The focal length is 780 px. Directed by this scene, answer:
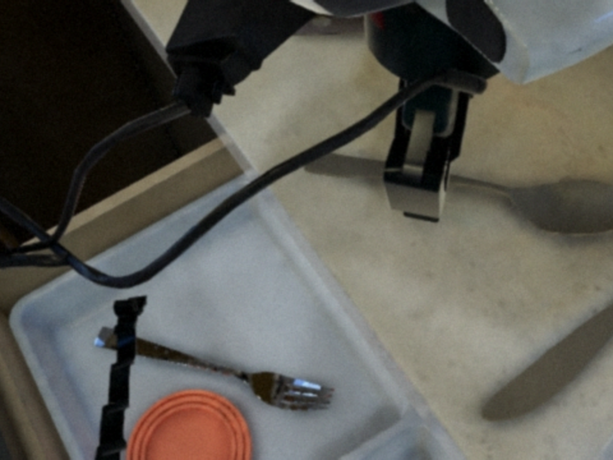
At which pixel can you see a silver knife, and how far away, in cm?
[572, 355], 41.8 cm

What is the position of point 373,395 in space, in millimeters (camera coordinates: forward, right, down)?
(590, 51, 125)

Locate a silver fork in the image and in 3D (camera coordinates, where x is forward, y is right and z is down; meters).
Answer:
(273,383), at (0.599, -0.025, 0.118)

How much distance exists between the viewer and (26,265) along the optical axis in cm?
33.5

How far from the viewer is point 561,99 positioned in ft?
1.680

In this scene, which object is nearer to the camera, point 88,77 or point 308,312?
point 308,312

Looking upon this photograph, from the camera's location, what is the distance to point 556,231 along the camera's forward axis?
455 mm

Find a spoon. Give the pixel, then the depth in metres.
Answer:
(577, 203), 0.466 metres

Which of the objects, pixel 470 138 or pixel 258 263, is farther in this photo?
pixel 258 263

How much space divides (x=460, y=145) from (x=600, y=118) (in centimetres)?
15.7

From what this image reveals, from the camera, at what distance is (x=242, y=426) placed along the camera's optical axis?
1.912 feet

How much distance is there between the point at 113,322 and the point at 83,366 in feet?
0.136

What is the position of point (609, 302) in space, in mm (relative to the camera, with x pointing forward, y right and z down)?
(437, 171, 41)

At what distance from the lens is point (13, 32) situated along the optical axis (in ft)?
2.666

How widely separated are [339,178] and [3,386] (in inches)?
10.48

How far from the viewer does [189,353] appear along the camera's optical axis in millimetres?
621

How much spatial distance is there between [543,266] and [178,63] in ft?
0.831

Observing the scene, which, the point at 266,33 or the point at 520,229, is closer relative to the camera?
the point at 266,33

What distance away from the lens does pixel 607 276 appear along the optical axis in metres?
0.445

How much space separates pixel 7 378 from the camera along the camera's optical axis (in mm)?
531
